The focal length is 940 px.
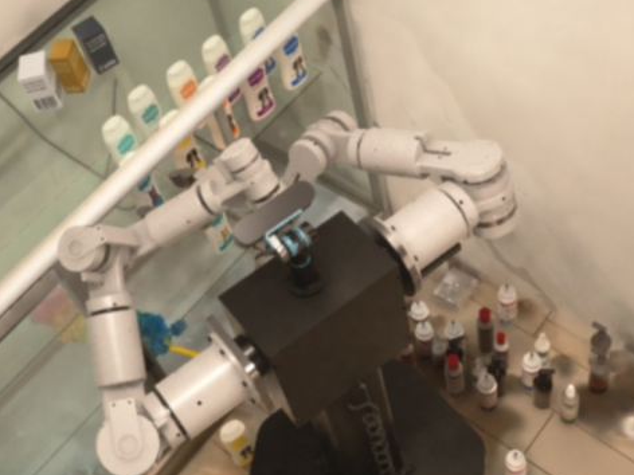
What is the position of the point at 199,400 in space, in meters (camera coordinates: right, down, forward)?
(-0.203, 0.282, 1.628)

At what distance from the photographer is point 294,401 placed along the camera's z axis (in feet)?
5.700

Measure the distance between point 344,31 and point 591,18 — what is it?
27.75 inches

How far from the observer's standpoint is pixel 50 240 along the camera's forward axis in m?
1.876

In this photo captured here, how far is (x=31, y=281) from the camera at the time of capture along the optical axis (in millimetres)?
1847

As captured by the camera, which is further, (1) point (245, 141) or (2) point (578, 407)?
(2) point (578, 407)

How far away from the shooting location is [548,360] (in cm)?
262.1

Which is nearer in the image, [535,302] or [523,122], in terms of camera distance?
[523,122]

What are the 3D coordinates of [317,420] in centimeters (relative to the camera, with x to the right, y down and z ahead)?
(0.1, 39.8, 205.7)

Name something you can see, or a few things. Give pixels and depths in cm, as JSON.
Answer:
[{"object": "dark trigger bottle", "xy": [546, 388], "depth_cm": 252.3}, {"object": "pump bottle", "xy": [595, 381], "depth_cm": 256.1}, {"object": "white carton", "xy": [47, 85], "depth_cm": 205.1}]

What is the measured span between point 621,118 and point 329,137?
612 millimetres

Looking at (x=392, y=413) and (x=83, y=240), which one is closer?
(x=83, y=240)

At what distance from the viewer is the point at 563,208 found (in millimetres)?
2372

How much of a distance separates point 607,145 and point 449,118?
45.1 centimetres

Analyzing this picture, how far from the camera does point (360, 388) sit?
1898mm

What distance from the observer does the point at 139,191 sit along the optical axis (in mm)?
2115

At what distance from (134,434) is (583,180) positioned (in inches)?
48.60

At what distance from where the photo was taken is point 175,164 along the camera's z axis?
7.302ft
